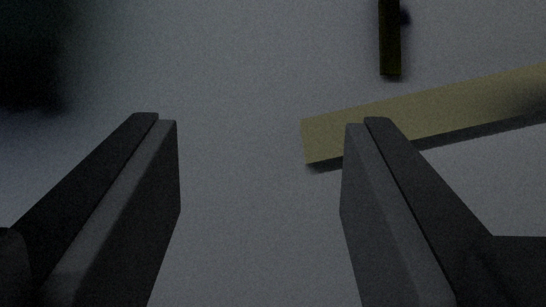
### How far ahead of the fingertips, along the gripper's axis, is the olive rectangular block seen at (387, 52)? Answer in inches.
6.0 inches

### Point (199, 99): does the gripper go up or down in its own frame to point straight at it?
Down

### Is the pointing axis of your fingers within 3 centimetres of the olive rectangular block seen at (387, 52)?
No

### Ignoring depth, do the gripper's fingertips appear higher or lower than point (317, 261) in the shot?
Higher

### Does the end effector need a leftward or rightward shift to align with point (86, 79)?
Left

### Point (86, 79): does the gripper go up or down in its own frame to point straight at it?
Down

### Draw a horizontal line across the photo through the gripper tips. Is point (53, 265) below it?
Yes

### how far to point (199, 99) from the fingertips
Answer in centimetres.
15.9 centimetres

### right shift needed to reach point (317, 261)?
Yes

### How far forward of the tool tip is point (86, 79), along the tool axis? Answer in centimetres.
15.7 centimetres

